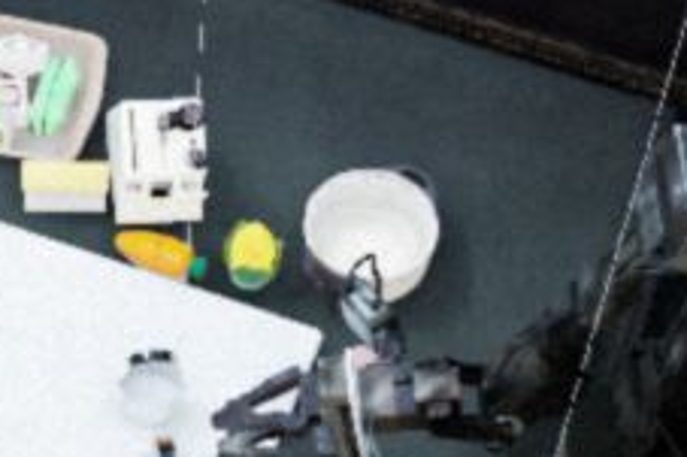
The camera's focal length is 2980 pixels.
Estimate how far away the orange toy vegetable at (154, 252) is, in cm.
263.5
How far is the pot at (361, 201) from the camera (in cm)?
261.3
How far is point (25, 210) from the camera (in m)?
2.601
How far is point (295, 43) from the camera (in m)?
2.729
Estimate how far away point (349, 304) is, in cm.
236.4
